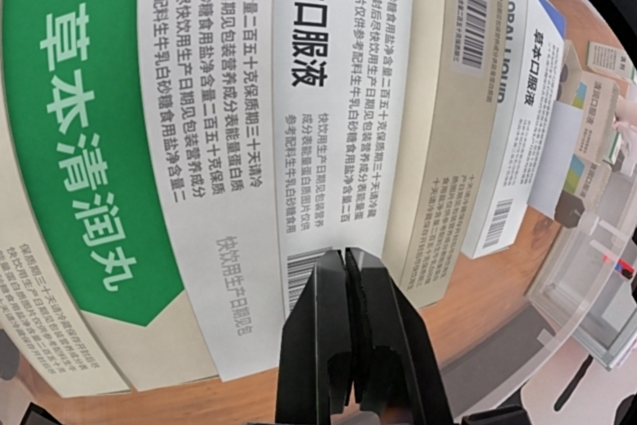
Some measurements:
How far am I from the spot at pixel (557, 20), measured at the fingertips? 16.6 cm.
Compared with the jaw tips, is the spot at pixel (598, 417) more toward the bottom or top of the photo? Bottom.
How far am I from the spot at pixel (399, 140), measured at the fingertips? 4.5 cm.
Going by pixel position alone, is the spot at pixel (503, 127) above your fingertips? Yes.
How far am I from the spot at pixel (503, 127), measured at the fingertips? 9.8 cm.
